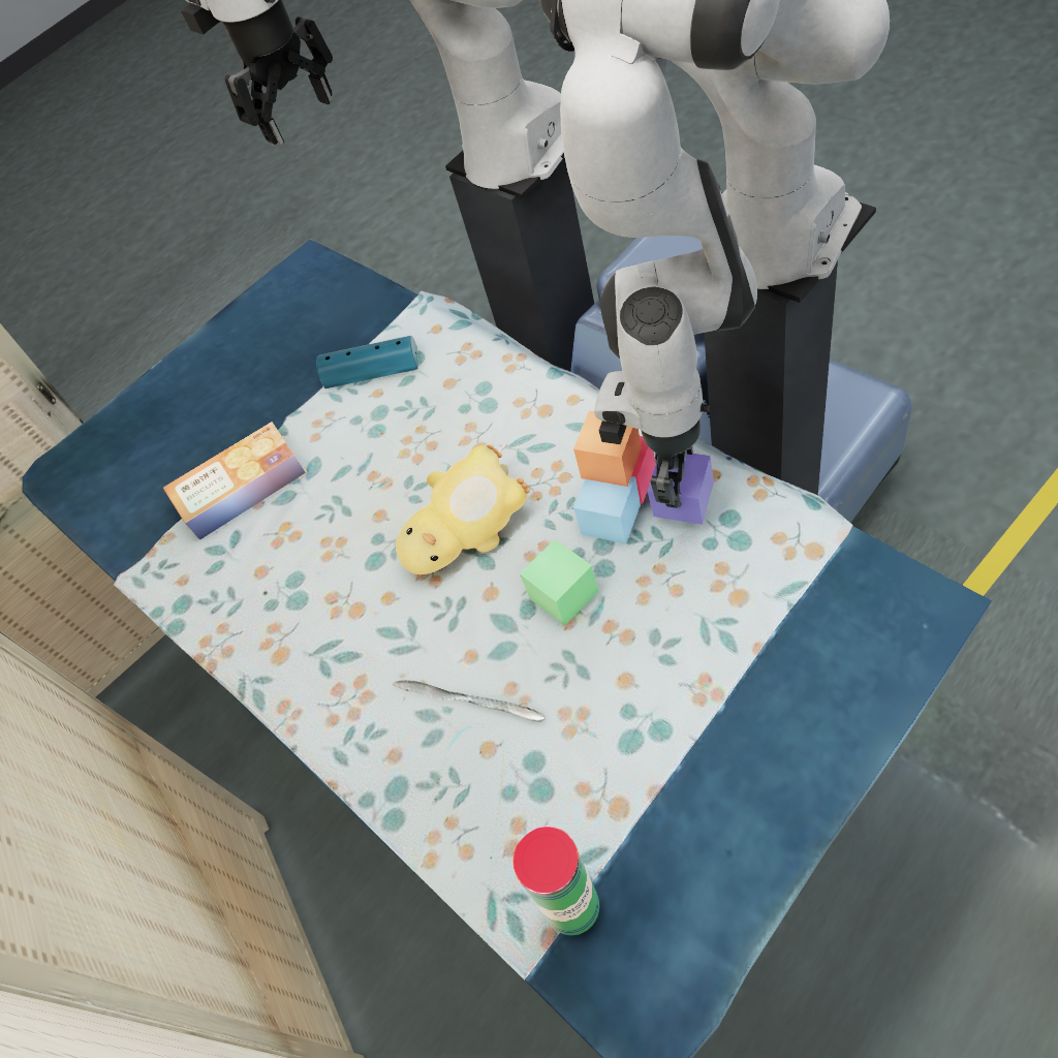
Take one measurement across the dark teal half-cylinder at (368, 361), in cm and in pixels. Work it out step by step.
Actual size ≈ 17.5 cm
Endpoints: (317, 372), (417, 351)
Apparent size = sqrt((417 - 317)^2 + (372 - 351)^2) = 102 px
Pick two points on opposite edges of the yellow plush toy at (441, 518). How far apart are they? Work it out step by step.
Actual size ≈ 20.4 cm
Endpoints: (395, 542), (522, 479)
Apparent size = sqrt((522 - 395)^2 + (542 - 479)^2) = 142 px
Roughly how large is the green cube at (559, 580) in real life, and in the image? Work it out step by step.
Actual size ≈ 9.6 cm
Endpoints: (536, 557), (584, 605)
Apparent size = sqrt((584 - 536)^2 + (605 - 557)^2) = 68 px
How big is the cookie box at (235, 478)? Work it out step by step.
Actual size ≈ 20.0 cm
Endpoints: (179, 514), (288, 445)
Apparent size = sqrt((288 - 179)^2 + (514 - 445)^2) = 129 px
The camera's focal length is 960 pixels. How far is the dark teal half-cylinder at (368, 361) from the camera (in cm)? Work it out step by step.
Distance from the camera = focal length * actual size / apparent size = 960 * 17.5 / 102 = 164.7 cm
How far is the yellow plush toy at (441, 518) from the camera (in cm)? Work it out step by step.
Distance from the camera = focal length * actual size / apparent size = 960 * 20.4 / 142 = 137.9 cm
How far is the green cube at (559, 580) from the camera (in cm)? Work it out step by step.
Distance from the camera = focal length * actual size / apparent size = 960 * 9.6 / 68 = 135.5 cm
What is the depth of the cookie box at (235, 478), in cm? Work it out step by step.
Distance from the camera = focal length * actual size / apparent size = 960 * 20.0 / 129 = 148.8 cm
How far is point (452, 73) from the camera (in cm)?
144.0
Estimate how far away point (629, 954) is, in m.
1.091
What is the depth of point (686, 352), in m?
1.075
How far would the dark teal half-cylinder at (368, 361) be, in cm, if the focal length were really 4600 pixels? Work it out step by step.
Distance from the camera = focal length * actual size / apparent size = 4600 * 17.5 / 102 = 789.2 cm
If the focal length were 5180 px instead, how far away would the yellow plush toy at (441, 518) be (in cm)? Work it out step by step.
Distance from the camera = focal length * actual size / apparent size = 5180 * 20.4 / 142 = 744.2 cm
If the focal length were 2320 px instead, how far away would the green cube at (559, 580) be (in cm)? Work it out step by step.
Distance from the camera = focal length * actual size / apparent size = 2320 * 9.6 / 68 = 327.5 cm
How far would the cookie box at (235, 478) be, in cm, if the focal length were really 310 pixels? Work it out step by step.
Distance from the camera = focal length * actual size / apparent size = 310 * 20.0 / 129 = 48.1 cm
